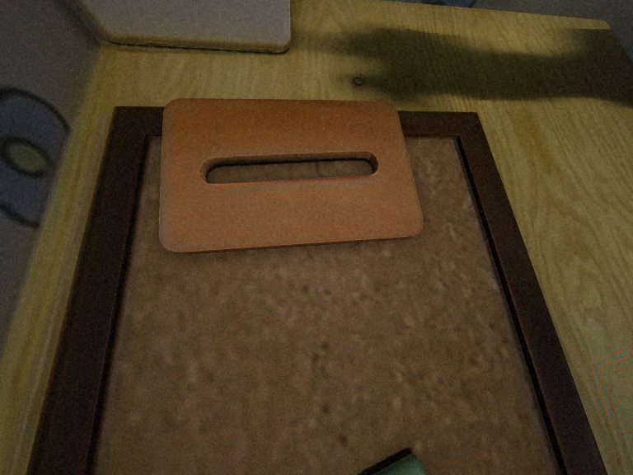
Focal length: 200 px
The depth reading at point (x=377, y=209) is 14.1 cm.
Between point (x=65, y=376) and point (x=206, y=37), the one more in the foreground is point (x=65, y=376).
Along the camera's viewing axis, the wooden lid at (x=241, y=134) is 14.4 cm out.
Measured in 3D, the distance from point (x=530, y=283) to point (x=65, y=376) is 28.7 cm.
